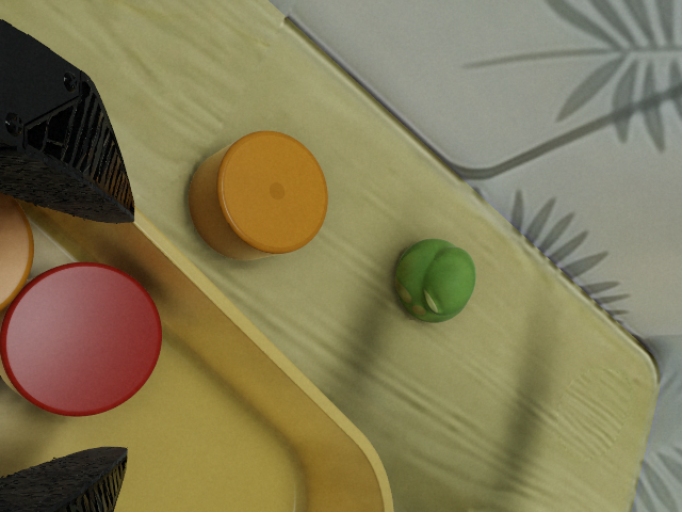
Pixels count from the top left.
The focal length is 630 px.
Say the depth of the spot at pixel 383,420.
Roughly 13.3 inches.
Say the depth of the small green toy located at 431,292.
Roughly 13.0 inches.
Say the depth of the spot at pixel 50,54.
Roughly 5.4 inches.
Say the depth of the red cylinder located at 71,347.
Roughly 8.6 inches.
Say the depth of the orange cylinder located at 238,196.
Roughly 10.3 inches.
